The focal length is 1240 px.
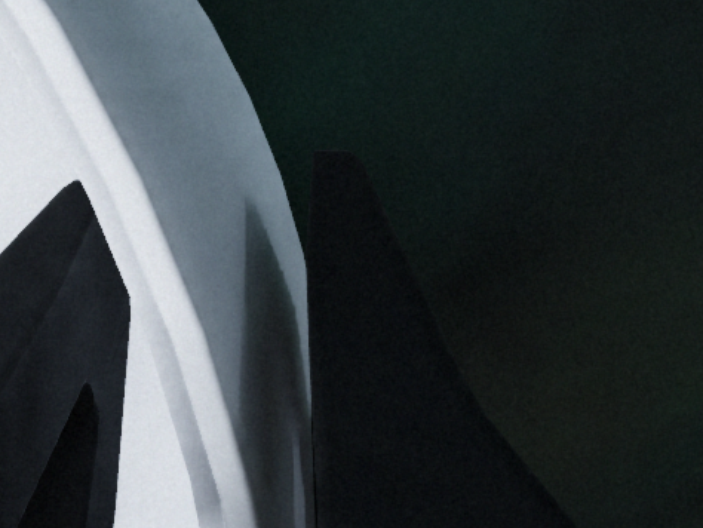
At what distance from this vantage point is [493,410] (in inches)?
7.17

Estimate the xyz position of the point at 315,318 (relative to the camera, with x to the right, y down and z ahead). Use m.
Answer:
(-0.002, 0.003, 0.066)

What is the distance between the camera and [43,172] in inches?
5.42

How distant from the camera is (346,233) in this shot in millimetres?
76

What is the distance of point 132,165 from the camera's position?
60 millimetres

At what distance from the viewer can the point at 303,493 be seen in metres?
0.09

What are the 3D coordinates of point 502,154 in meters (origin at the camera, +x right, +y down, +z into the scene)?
(0.021, -0.016, 0.176)

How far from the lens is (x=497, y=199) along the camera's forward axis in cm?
17.7

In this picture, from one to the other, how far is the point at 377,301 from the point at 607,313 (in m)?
0.12

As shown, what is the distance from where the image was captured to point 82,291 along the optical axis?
8.2cm

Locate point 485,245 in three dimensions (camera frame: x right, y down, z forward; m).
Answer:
(0.019, -0.003, 0.178)

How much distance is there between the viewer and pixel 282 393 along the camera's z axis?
0.269 feet

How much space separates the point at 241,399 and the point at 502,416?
12.1 cm

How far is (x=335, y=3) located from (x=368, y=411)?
0.400ft

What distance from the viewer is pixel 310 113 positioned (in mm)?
175
